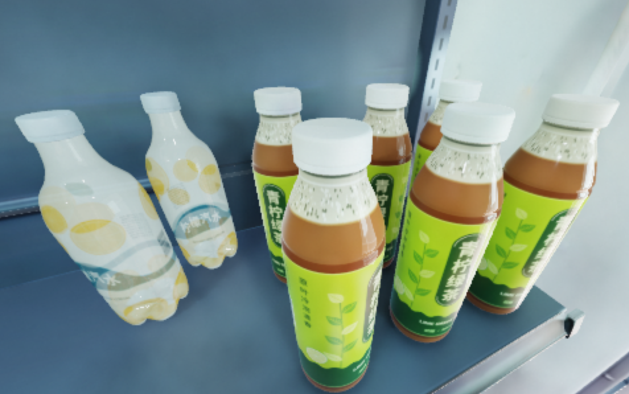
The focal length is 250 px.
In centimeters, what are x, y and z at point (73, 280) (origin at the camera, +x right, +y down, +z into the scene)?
(-29.4, 10.6, 34.1)

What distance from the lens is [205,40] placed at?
29.3cm

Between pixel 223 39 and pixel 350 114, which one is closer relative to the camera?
pixel 223 39

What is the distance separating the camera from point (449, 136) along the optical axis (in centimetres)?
15.1

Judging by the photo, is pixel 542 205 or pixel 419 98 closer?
pixel 542 205

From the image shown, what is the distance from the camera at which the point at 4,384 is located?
0.239 meters

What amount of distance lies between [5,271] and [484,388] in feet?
1.815

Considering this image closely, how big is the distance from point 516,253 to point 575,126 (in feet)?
0.357

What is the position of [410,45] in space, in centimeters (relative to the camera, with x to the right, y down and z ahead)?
(14.3, -21.7, 36.5)

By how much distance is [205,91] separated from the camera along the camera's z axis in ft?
1.035

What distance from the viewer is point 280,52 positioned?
0.320 meters

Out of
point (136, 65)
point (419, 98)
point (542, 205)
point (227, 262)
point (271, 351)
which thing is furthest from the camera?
point (419, 98)

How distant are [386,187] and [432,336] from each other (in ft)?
0.483

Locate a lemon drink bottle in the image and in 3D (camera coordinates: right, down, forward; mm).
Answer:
[197,195], at (-119, -1, 280)

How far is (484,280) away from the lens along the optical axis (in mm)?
238

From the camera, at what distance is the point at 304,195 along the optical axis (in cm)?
12.6

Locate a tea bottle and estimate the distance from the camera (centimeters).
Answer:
(328, 218), 12.1 centimeters

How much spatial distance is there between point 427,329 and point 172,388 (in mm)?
228

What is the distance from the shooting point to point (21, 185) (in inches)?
12.01

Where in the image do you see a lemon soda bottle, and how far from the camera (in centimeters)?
(134,262), 23.1 centimeters
